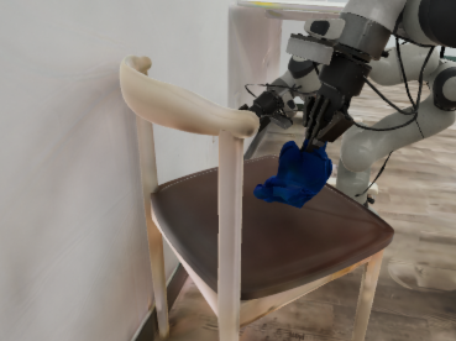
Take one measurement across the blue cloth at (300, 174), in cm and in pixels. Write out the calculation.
Actual size ≈ 8.9 cm
Edge pixels: (278, 160), (321, 188)
Apparent size = √((321 - 278)² + (188 - 160)²) = 51 px
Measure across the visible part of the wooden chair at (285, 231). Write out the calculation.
Actual size ≈ 48.9 cm
Edge pixels: (149, 253), (379, 217)
Apparent size = √((379 - 149)² + (253 - 217)²) = 233 px
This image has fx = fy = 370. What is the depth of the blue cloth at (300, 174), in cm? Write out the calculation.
Depth = focal length × actual size / apparent size = 370 × 8.9 / 51 = 64.6 cm
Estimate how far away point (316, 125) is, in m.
0.617
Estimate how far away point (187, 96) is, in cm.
41.9
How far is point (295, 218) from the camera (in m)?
0.673
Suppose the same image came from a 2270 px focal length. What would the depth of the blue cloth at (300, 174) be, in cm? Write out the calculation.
Depth = focal length × actual size / apparent size = 2270 × 8.9 / 51 = 396.1 cm
